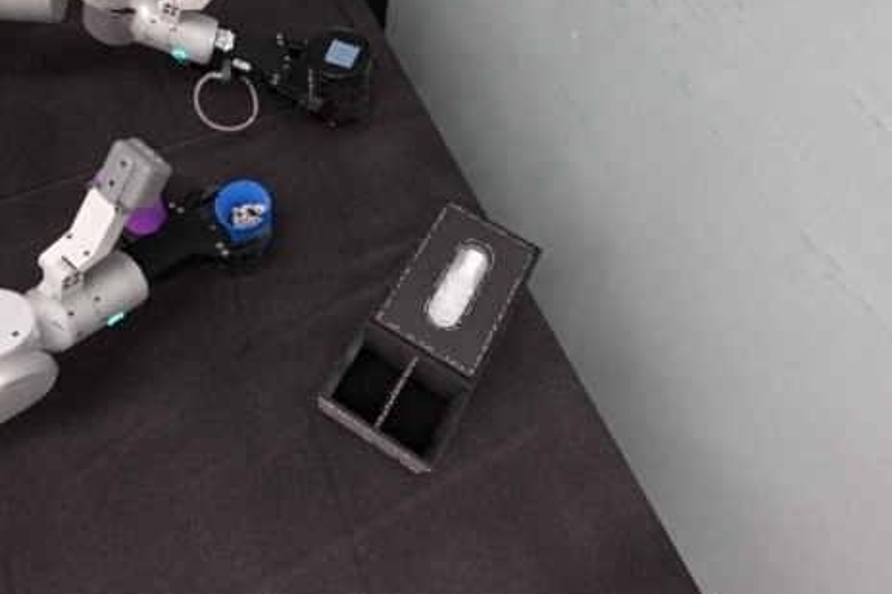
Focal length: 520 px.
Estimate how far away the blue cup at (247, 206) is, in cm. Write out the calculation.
Physical span ~ 6.2 cm
Edges: (219, 220), (268, 196)
Span in pixels = sqrt((268 - 219)**2 + (220 - 196)**2) = 55 px
Depth = focal length * physical span / span in pixels = 520 * 6.2 / 55 = 58.6 cm
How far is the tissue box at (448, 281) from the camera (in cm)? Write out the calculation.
Physical span ~ 11.5 cm
Edges: (409, 258), (503, 315)
Span in pixels = sqrt((503 - 409)**2 + (315 - 258)**2) = 110 px
Depth = focal length * physical span / span in pixels = 520 * 11.5 / 110 = 54.4 cm
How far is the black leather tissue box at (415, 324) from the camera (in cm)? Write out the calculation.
Physical span ~ 12.7 cm
Edges: (375, 302), (486, 363)
Span in pixels = sqrt((486 - 375)**2 + (363 - 302)**2) = 127 px
Depth = focal length * physical span / span in pixels = 520 * 12.7 / 127 = 52.0 cm
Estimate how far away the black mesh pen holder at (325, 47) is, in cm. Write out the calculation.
Physical span ~ 13.1 cm
Edges: (339, 26), (339, 126)
Span in pixels = 126 - 26 = 100 px
Depth = focal length * physical span / span in pixels = 520 * 13.1 / 100 = 68.1 cm
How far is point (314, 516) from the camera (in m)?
0.527
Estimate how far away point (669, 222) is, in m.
0.741
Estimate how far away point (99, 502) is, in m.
0.516
